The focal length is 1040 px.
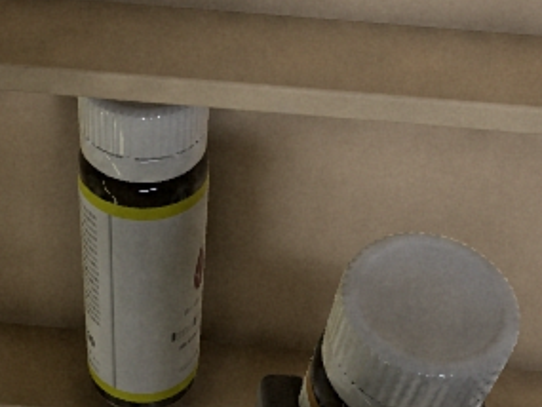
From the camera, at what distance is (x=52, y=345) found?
0.23 m

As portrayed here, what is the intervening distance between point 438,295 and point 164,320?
8.2 cm

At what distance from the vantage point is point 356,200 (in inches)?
8.26

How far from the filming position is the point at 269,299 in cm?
22.9

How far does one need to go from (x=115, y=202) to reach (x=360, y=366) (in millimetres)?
68

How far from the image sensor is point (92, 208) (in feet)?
0.61

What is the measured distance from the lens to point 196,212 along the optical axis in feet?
0.62

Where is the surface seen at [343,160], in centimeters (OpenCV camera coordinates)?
(1.4, -0.8, 20.3)

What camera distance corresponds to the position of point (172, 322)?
203 millimetres

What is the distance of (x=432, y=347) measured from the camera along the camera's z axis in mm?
126

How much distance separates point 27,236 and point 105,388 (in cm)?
3.6

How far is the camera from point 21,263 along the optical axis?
0.23 m

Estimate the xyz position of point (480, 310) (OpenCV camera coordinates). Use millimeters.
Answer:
(26, 13, 131)

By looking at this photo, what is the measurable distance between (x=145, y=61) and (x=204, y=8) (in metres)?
0.02

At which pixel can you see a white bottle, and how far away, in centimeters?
[130, 221], 18.3 centimeters
